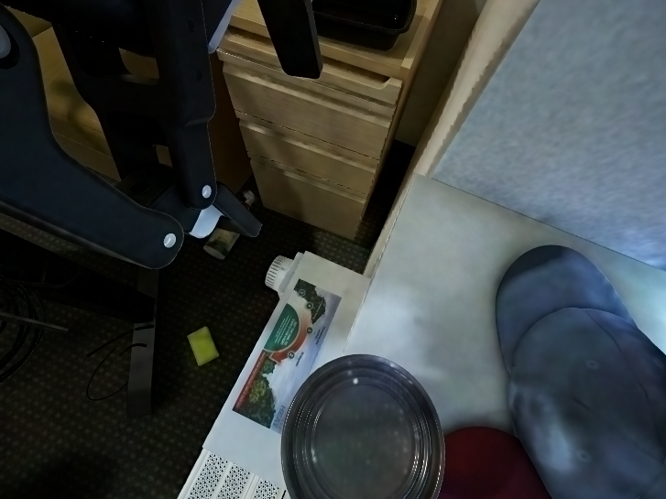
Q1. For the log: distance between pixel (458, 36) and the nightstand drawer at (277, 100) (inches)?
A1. 25.6 inches.

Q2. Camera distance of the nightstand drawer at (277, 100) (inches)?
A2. 24.5 inches.

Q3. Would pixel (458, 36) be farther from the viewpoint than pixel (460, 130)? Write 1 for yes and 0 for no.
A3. 1

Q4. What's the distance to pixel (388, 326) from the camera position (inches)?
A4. 10.1 inches.

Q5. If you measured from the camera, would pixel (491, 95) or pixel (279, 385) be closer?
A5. Pixel (491, 95).

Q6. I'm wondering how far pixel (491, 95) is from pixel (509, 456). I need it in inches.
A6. 11.5 inches.

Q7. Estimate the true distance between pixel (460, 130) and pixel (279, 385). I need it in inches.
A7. 15.1 inches.

